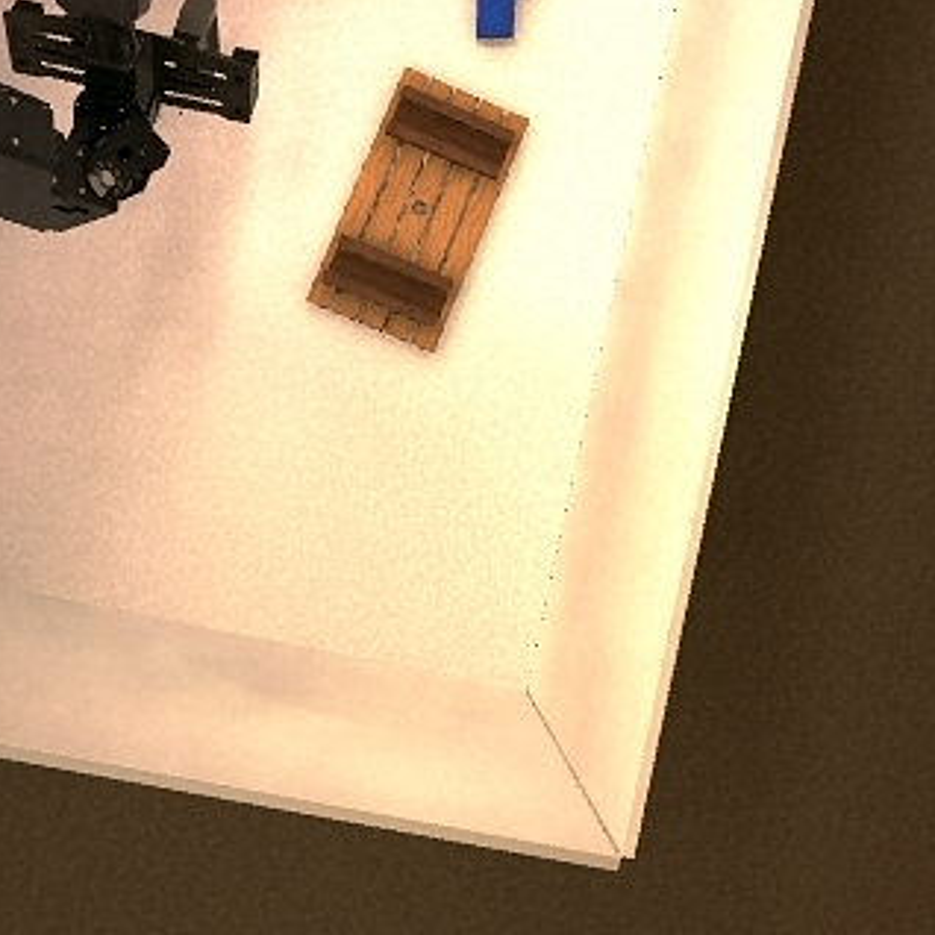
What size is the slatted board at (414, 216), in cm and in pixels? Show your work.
True size ≈ 19.0 cm
Edge pixels: (370, 325), (467, 91)
Size in the image = sqrt((467 - 370)^2 + (325 - 91)^2) = 253 px
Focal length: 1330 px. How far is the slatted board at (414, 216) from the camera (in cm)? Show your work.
Distance = focal length * true size / size in the image = 1330 * 19.0 / 253 = 99.9 cm
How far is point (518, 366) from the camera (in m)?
0.992
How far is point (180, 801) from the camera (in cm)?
165.4
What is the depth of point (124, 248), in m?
0.961
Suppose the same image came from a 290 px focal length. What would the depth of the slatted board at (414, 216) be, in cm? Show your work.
Distance = focal length * true size / size in the image = 290 * 19.0 / 253 = 21.8 cm
